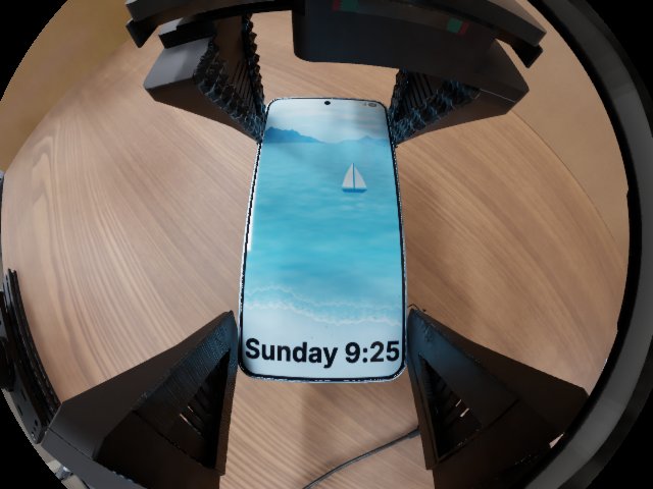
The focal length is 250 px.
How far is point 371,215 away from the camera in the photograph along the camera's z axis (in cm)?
10.6

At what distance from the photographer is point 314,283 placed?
0.323ft

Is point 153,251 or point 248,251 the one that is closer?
point 248,251

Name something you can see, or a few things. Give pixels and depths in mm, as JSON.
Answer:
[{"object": "phone", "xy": [311, 161], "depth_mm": 113}]

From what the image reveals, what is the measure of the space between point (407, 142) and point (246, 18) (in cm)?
19.9

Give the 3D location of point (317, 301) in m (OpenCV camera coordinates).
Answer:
(-0.003, 0.023, 0.097)

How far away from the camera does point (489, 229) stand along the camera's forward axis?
0.207 m

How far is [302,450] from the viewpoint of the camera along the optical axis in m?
0.144

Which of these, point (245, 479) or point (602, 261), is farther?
point (602, 261)

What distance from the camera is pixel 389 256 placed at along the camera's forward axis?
10.2cm

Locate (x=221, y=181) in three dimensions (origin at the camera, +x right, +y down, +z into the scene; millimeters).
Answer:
(-95, -57, 204)

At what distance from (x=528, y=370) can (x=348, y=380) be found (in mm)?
67

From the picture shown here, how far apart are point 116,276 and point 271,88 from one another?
10.35 inches

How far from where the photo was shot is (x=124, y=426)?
0.027 metres

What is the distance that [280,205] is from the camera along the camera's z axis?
0.350 feet

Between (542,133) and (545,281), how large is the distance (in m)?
0.248

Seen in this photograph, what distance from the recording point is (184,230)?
189mm

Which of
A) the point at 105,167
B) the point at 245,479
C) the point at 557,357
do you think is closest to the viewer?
the point at 245,479
